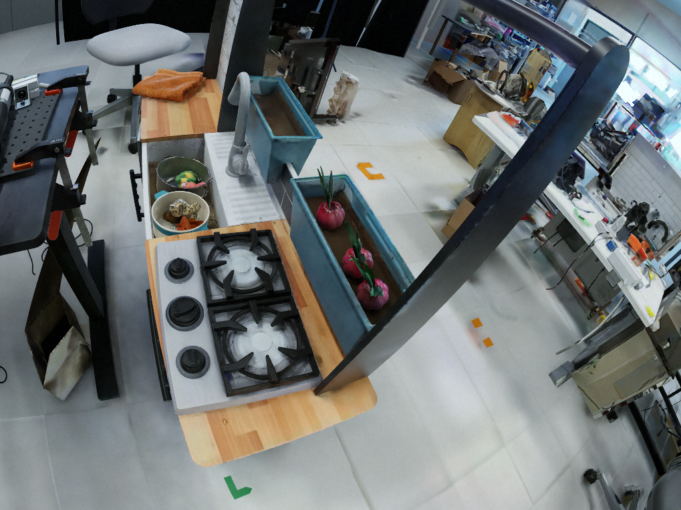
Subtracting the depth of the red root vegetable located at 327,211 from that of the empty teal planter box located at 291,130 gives 180 millimeters.
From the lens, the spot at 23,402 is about 666 millimeters away.
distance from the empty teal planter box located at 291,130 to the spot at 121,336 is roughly 851 millimeters
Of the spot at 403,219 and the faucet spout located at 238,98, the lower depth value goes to the faucet spout located at 238,98.
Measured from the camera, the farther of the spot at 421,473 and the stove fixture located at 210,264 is the spot at 421,473.
